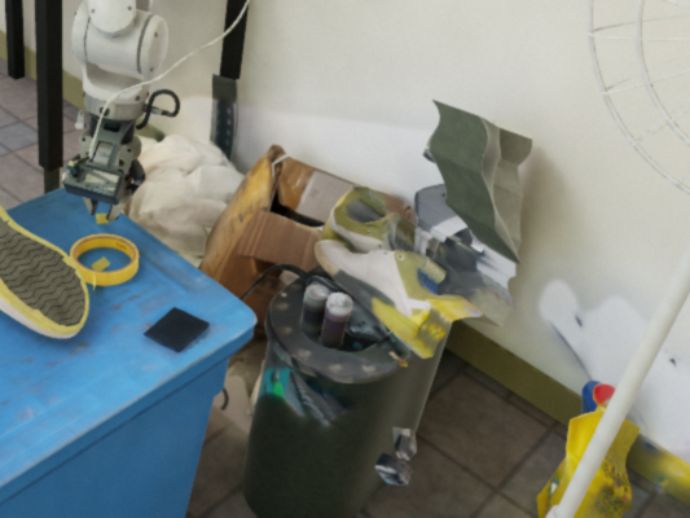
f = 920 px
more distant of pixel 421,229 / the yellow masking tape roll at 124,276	pixel 421,229
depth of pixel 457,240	1.57 m
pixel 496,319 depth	1.57 m
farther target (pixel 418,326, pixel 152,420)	pixel 418,326
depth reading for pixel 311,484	1.48 m
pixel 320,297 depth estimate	1.35 m
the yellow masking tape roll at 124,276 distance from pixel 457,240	0.61 m
